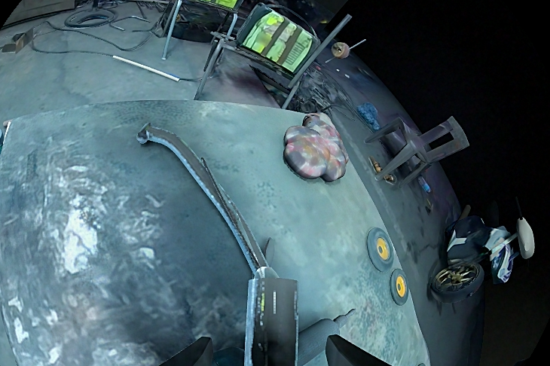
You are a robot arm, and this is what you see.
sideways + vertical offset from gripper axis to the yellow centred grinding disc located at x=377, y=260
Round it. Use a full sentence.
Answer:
In the end effector's frame, pointing the fingers straight at the yellow centred grinding disc located at x=377, y=260 calls for a shift of 22 cm to the right and 6 cm down.
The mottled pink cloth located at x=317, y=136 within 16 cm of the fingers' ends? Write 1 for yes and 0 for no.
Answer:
0
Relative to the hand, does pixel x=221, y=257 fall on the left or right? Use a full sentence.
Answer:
To grasp pixel x=221, y=257, the jaws have to slide left.
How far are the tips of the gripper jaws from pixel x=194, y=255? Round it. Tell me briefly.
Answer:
Distance from the fingertips to pixel x=194, y=255: 16 cm.
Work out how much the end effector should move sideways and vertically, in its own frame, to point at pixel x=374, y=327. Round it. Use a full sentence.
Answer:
The in-plane displacement from the gripper axis to pixel x=374, y=327 amounts to 20 cm to the right and 17 cm down.
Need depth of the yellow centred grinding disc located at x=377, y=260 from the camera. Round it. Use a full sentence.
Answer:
The distance from the camera to the yellow centred grinding disc located at x=377, y=260 is 36 cm.
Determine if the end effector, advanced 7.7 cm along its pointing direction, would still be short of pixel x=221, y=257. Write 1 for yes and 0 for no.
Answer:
1
